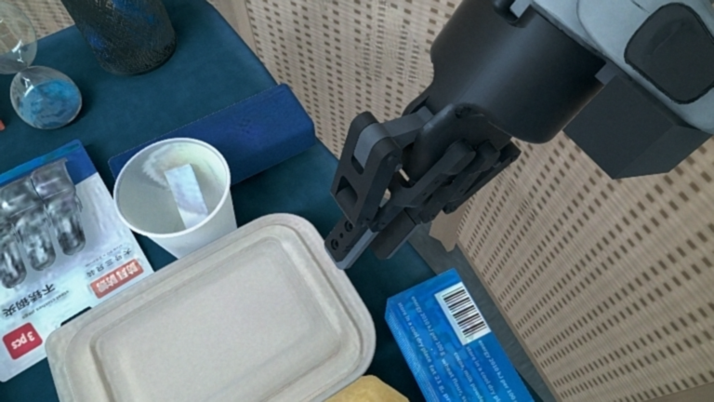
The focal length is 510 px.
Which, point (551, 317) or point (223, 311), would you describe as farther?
point (551, 317)

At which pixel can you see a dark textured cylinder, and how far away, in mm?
(110, 37), 451 mm

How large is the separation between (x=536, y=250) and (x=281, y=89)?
0.56 meters

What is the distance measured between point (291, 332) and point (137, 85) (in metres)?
0.31

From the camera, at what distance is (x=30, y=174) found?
417 mm

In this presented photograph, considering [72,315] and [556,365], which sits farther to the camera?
[556,365]

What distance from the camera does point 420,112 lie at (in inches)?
9.23

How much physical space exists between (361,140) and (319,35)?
70.2 cm

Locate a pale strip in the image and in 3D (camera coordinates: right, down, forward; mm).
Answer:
(178, 180), at (-130, -15, 370)

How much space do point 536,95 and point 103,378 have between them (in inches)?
11.33

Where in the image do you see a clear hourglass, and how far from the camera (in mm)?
[37, 107], 435 mm

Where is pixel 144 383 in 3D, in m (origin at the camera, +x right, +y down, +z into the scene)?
(-0.127, 0.109, 0.304)

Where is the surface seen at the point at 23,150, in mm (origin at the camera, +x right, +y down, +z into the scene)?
(-297, -45, 454)

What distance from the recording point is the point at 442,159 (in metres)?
0.25

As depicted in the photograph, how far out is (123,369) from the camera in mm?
308

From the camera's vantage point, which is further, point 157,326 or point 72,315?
point 72,315

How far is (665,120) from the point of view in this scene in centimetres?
16.3

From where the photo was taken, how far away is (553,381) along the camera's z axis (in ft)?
3.19

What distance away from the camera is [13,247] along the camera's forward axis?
0.38 m

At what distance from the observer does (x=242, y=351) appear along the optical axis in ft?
1.03
